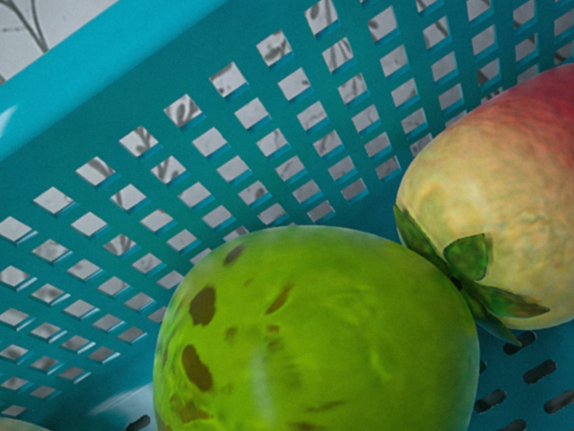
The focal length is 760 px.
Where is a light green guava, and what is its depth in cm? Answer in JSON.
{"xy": [318, 312], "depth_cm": 14.7}
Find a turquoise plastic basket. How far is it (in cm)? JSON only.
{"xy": [170, 45], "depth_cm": 12.9}
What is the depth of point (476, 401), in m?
0.21
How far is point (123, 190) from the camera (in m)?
0.24
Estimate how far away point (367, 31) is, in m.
0.15
